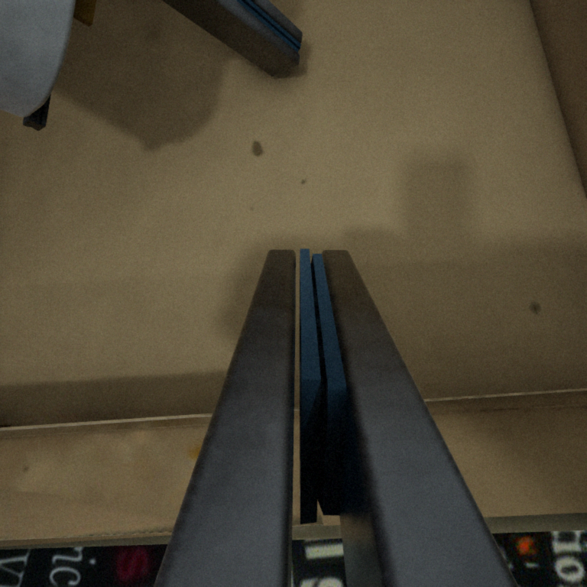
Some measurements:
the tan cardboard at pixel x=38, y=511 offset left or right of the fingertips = Left: 0.103m
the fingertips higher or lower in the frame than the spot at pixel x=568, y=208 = Lower
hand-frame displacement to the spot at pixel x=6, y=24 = Left: 0.078m / up: 0.060m / forward: 0.037m
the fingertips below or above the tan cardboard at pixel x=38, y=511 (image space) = Above
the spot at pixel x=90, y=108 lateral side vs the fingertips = Left
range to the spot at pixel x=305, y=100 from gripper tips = 0.162m
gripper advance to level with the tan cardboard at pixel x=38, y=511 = 0.032m
